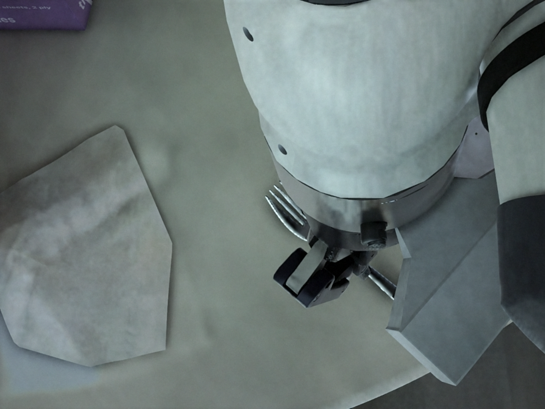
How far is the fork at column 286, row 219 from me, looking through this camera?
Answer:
Somewhere near 605 mm.
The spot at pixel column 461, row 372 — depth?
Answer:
Somewhere near 335 mm.
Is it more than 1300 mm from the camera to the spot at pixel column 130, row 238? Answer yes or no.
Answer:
no
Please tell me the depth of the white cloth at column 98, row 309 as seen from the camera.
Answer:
Close to 595 mm.
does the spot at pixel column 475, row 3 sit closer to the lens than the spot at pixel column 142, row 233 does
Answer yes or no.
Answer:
yes
